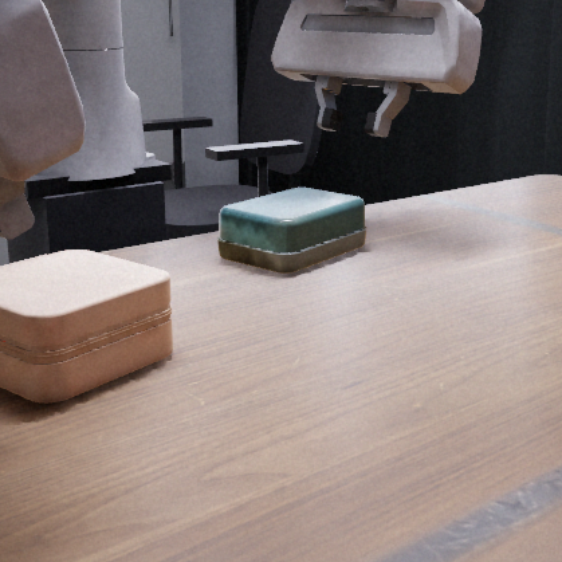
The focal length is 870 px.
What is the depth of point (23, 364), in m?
0.452
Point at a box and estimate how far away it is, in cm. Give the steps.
Position in the image: (358, 238)
Endpoints: (222, 257), (360, 247)
Size in the image = √((360 - 222)² + (257 - 247)²) = 138 px
True size ≈ 11.7 cm
Distance = focal length × true size / size in the image = 870 × 11.7 / 138 = 73.8 cm
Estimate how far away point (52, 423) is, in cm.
43.5
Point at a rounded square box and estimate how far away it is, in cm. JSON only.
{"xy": [78, 338], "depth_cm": 45.8}
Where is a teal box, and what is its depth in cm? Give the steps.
Position in the image: (259, 227)
Endpoints: (220, 238), (364, 202)
Size in the image = √((364 - 220)² + (238 - 202)²) = 148 px
True size ≈ 12.5 cm
Distance = focal length × true size / size in the image = 870 × 12.5 / 148 = 73.5 cm
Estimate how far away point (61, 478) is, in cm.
38.6
